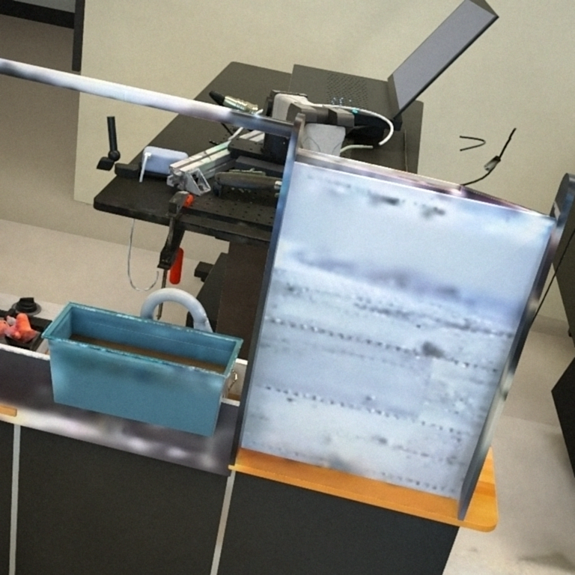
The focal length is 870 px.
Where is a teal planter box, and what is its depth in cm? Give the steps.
Location: (98, 357)
Opposite edges: (48, 348), (226, 387)
Apparent size = sqrt((226 - 48)**2 + (387 - 348)**2) = 182 px
Actual size ~ 25.0 cm
Distance = focal length * actual size / apparent size = 870 * 25.0 / 182 = 119.5 cm
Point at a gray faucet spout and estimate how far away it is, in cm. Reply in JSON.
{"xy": [182, 299], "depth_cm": 123.2}
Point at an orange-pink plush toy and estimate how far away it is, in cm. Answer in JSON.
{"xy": [18, 326], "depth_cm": 139.5}
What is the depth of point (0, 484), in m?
1.382
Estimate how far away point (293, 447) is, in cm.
128.5
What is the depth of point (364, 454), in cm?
126.9
